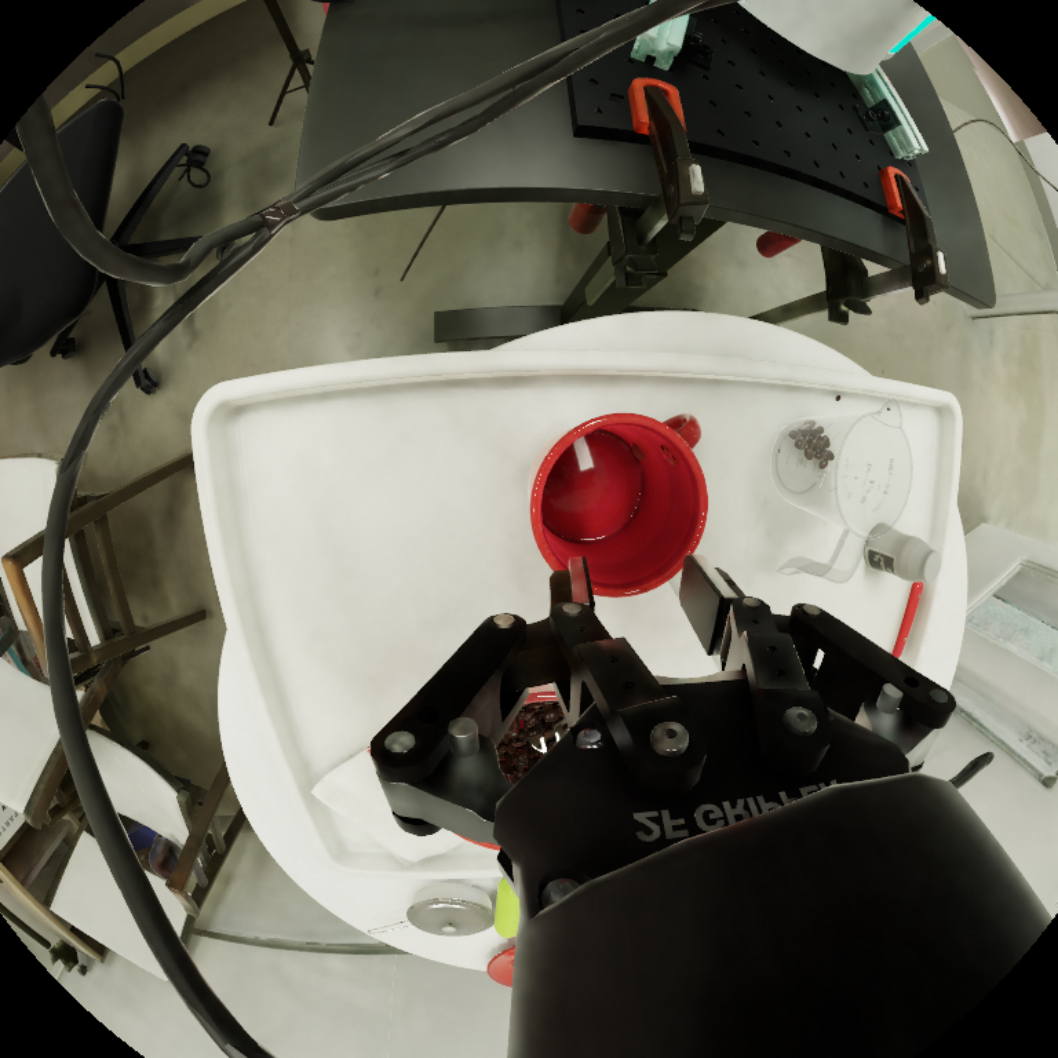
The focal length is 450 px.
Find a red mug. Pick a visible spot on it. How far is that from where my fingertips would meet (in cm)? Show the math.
Where the fingertips would meet: pixel (633, 580), depth ≈ 16.8 cm
Red mug: pixel (630, 513), depth ≈ 29.5 cm
Ahead = object depth − fingertip depth = 29.5 − 16.8 = 12.7 cm
Right of the fingertips ≈ 2.8 cm
Down from the fingertips ≈ -3.0 cm
Straight-line distance = √(ahead² + right² + down²) = √(12.7² + 2.8² + (-3.0)²) = 13.3 cm
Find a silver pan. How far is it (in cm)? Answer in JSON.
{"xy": [469, 893], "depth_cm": 36.9}
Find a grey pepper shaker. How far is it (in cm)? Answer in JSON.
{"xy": [893, 553], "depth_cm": 29.4}
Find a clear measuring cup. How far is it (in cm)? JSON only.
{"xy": [824, 458], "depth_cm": 22.9}
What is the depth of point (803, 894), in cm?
2.4
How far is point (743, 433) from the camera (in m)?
0.292
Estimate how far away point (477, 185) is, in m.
0.188
